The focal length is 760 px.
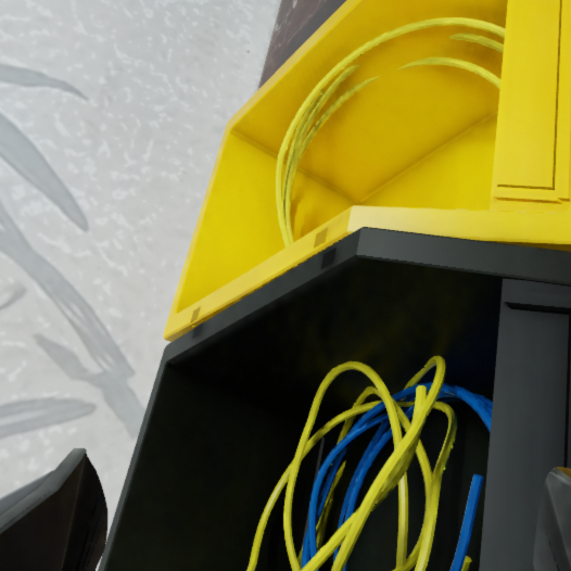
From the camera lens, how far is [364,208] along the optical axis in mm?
218

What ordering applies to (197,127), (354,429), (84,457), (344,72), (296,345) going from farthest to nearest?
(197,127) → (344,72) → (354,429) → (296,345) → (84,457)

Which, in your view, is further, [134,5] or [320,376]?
[134,5]

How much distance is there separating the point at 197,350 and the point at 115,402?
271 millimetres

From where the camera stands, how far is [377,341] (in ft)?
0.802

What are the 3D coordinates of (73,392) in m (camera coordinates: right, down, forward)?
(-0.145, 0.073, 0.528)

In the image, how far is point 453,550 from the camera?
9.34 inches

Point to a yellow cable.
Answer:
[390,471]

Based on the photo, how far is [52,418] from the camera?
0.515m

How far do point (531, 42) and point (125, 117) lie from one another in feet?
1.464

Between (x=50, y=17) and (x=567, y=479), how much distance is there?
637 millimetres

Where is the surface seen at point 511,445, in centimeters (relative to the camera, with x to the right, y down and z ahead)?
(5.2, 3.7, 17.5)

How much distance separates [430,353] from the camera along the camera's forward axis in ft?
0.794

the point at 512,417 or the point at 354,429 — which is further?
the point at 354,429

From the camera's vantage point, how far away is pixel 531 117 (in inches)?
8.84

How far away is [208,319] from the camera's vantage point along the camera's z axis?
0.284m

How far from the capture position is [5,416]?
501 mm

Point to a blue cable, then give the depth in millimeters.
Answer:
(363,471), 287 millimeters
